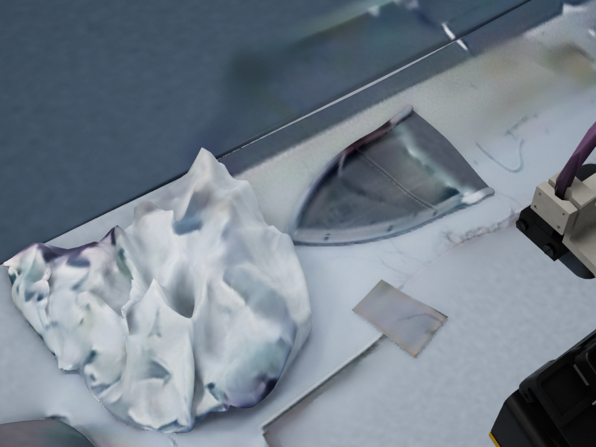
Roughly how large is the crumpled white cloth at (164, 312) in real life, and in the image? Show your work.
True size: about 23.4 cm
Edge pixels: (62, 370), (292, 240)
Size in pixels = sqrt((292 - 62)^2 + (370 - 240)^2) = 264 px
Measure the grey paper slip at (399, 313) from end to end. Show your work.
True size: about 7.4 cm
Edge pixels: (370, 291), (431, 337)
Size in pixels = sqrt((431 - 370)^2 + (337 - 291)^2) = 76 px
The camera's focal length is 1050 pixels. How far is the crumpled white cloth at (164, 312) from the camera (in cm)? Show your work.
Depth = focal length * true size / size in pixels = 1050 * 23.4 / 264 = 93.1 cm
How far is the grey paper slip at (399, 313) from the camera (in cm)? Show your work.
Depth = focal length * true size / size in pixels = 1050 * 7.4 / 76 = 102.2 cm
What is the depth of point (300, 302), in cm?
92.1
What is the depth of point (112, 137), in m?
1.129
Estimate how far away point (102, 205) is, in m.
1.065
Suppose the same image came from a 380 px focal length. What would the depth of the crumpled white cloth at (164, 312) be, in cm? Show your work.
Depth = focal length * true size / size in pixels = 380 * 23.4 / 264 = 33.7 cm
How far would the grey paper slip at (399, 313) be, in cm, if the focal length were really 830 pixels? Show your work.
Depth = focal length * true size / size in pixels = 830 * 7.4 / 76 = 80.8 cm
